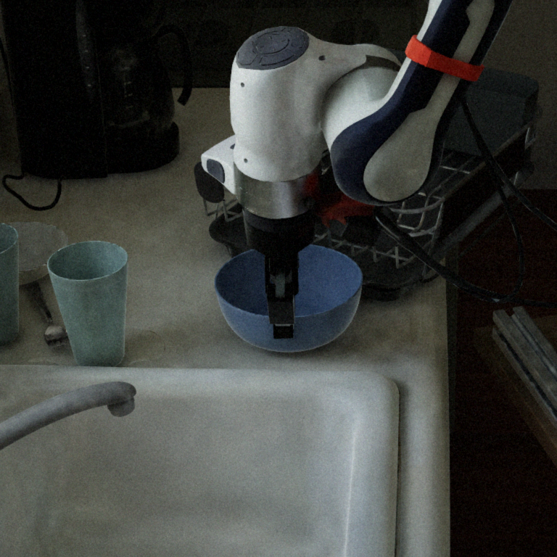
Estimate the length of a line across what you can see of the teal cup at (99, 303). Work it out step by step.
Actual span ≈ 7.4 cm
Edges: (58, 303), (126, 303)
Span in pixels = 126 - 58 = 68 px
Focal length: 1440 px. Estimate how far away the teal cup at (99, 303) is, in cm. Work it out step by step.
Distance = focal length × actual span / span in pixels = 1440 × 7.4 / 68 = 156.7 cm
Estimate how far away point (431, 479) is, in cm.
142.7
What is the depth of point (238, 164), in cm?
140.5
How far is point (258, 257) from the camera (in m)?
1.71
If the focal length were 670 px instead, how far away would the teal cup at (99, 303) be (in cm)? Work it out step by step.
Distance = focal length × actual span / span in pixels = 670 × 7.4 / 68 = 72.9 cm
